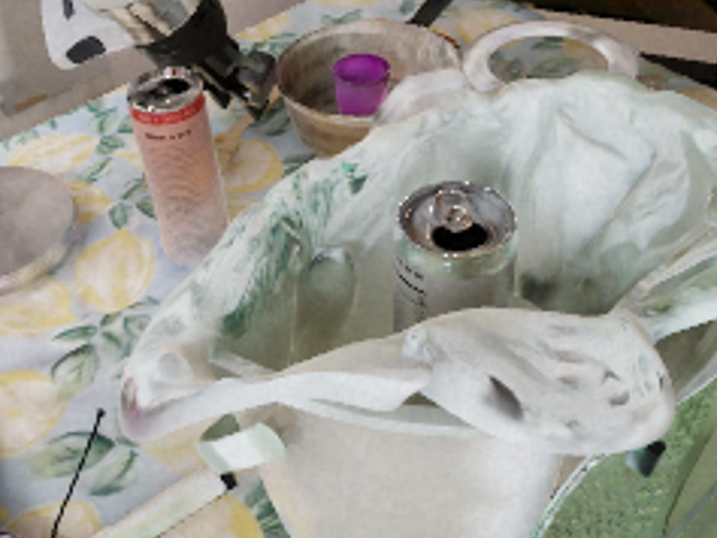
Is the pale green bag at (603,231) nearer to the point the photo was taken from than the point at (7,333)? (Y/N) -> Y
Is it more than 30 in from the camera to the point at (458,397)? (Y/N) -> N
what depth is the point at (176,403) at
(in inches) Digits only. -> 14.7
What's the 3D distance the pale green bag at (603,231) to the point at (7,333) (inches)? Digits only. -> 17.2
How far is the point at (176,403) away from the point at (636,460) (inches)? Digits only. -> 6.6
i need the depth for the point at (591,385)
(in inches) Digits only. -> 14.3
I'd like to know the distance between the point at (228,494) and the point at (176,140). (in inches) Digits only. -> 9.4
